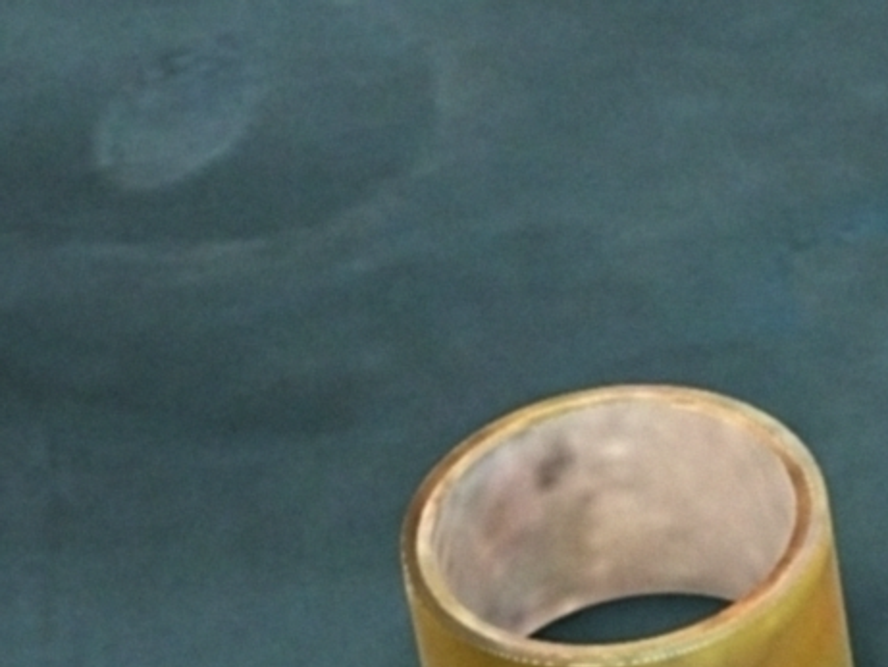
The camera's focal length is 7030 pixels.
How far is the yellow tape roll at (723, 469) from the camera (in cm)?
147.2
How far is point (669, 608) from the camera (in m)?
1.54
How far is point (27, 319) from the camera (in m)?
1.63
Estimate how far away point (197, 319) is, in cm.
162.8
